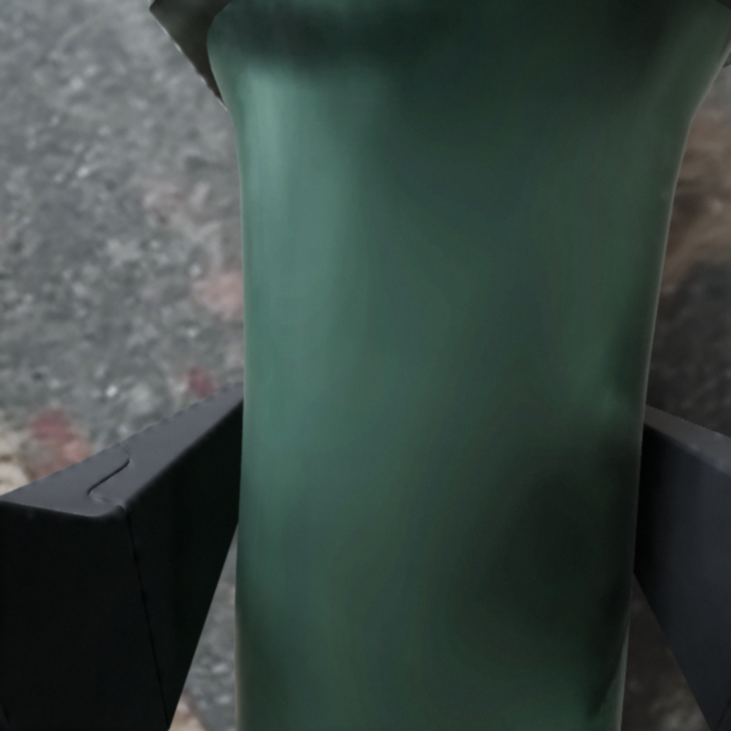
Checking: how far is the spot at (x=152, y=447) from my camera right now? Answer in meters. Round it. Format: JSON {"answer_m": 0.07}
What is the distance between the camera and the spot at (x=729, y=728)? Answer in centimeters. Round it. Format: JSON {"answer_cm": 7}
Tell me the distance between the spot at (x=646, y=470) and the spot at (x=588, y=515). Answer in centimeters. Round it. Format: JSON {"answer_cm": 3}
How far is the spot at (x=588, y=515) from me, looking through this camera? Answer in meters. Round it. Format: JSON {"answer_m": 0.06}
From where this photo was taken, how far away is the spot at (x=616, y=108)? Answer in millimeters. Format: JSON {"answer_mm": 56}
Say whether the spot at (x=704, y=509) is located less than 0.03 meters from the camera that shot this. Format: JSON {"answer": false}
